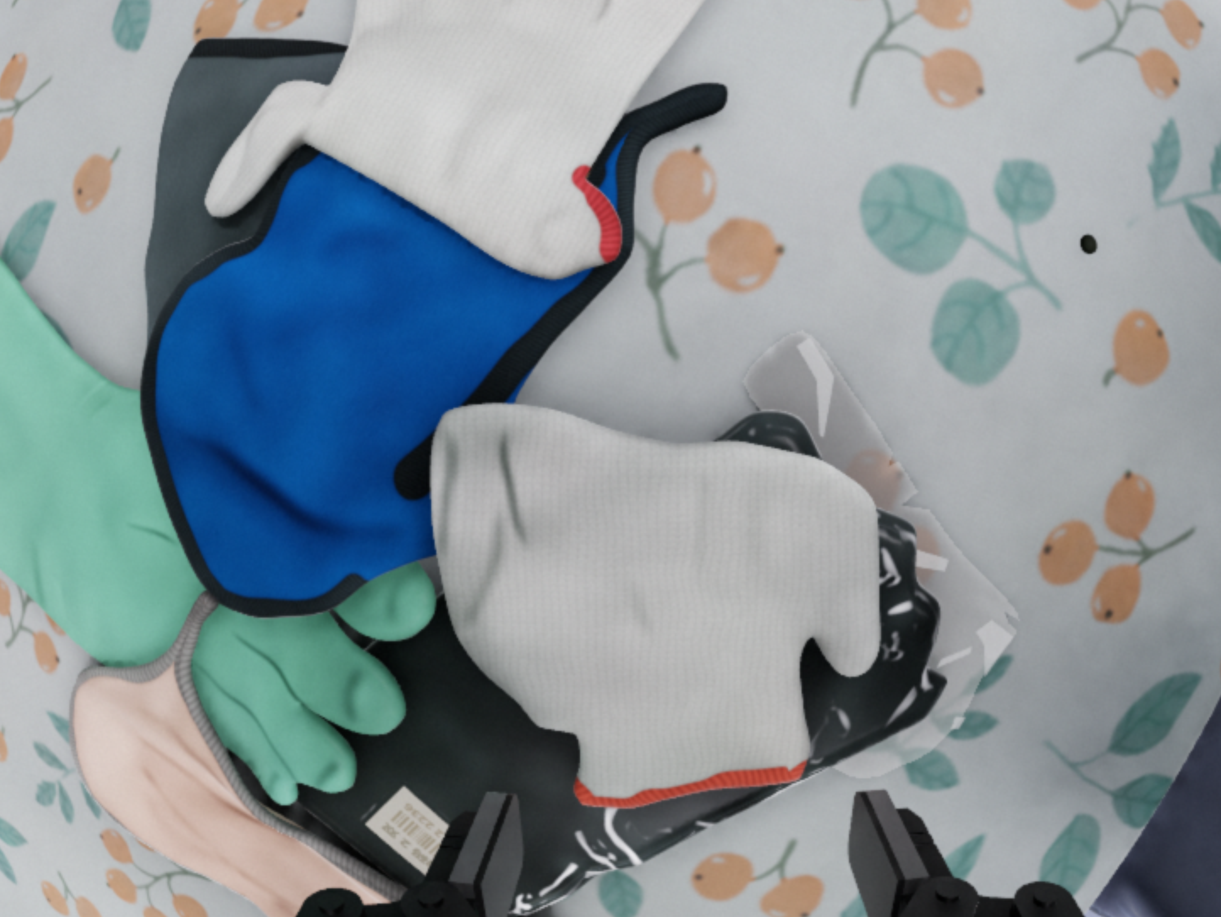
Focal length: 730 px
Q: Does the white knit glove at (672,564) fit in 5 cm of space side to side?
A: No
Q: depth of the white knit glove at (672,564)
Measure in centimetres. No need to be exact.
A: 19
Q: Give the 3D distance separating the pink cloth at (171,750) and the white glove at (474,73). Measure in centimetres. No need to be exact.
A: 26
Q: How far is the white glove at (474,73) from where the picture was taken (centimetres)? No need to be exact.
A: 19
